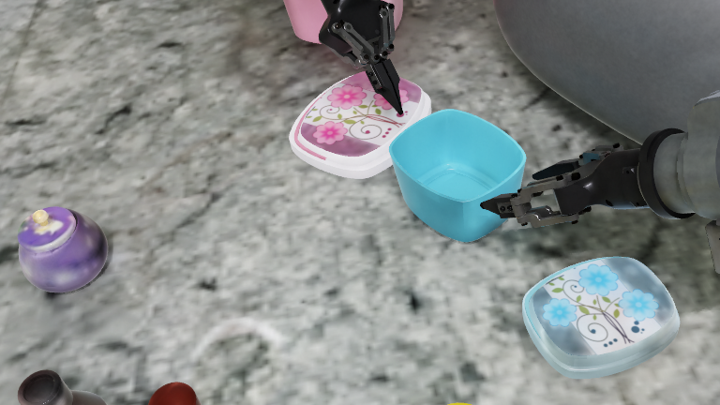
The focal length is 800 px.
If you measured from the camera, would the small purple jar seen at 63,264 or point 33,400 be closer? Tell me briefly.
Should be point 33,400.

What's the z-distance of the blue plastic container seen at 461,172 from the camera (m)? Tell me briefly.
Maybe 0.923 m.

Which of these two is further from the camera: point 652,158, point 465,211? Tell me briefly.
I think point 465,211.

How much is the distance from point 629,133 to the small purple jar seen at 63,264 (m)? Tell me briefly.
Just about 0.610 m.

Say the depth of point 503,5. Report lengths in m. Tell me briefly.
About 0.931 m from the camera.

Work out how far point 629,133 is from the camera's viewpoint. Report lengths in m. Tell me briefly.
0.847 m, roughly.

